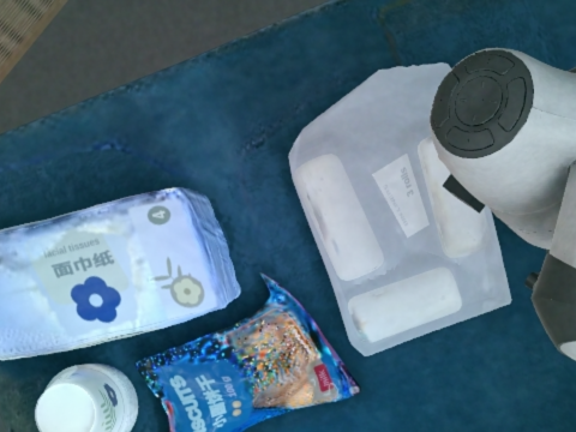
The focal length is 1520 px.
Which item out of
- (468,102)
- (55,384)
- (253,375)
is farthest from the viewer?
(253,375)

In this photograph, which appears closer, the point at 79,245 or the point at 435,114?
the point at 435,114

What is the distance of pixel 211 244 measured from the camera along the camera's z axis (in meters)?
1.289

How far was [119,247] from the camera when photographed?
1.267 meters

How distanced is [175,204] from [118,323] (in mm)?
110

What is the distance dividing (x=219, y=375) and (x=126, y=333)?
9.1cm

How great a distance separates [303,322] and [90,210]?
0.681 ft

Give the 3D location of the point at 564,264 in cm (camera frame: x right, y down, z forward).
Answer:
(16.0, 2.8, 88.3)

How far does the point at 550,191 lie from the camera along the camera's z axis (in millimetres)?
936

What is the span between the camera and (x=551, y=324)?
89.1 centimetres

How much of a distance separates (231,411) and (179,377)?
5.4cm

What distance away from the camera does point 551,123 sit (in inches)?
34.71

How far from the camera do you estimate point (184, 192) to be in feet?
4.221

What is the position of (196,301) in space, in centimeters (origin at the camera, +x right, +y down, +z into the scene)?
(-7.6, 7.1, 126.5)

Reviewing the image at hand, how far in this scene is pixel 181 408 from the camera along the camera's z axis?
4.300 ft

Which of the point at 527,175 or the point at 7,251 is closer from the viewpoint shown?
the point at 527,175

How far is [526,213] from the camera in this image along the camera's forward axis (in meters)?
0.960
